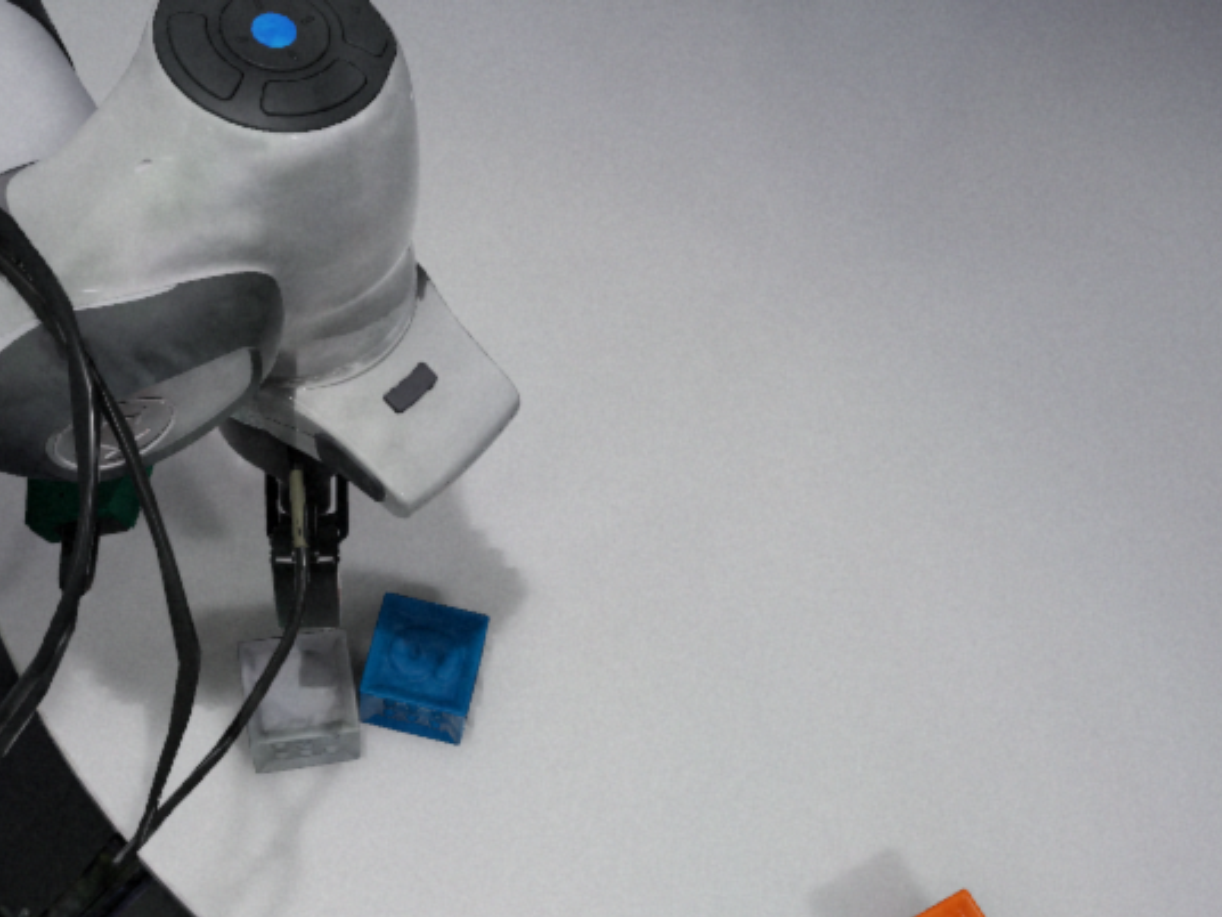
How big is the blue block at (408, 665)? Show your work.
Real size ≈ 5.5 cm
Endpoints: (367, 655), (476, 681)
Size in the image = √((476 − 367)² + (681 − 655)²) = 112 px
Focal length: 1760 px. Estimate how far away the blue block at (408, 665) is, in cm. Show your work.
Distance = focal length × real size ÷ size in the image = 1760 × 5.5 ÷ 112 = 86.4 cm
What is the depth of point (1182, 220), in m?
1.032
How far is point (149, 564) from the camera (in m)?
0.942
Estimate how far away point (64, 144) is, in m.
0.514
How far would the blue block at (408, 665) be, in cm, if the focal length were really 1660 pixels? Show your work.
Distance = focal length × real size ÷ size in the image = 1660 × 5.5 ÷ 112 = 81.5 cm
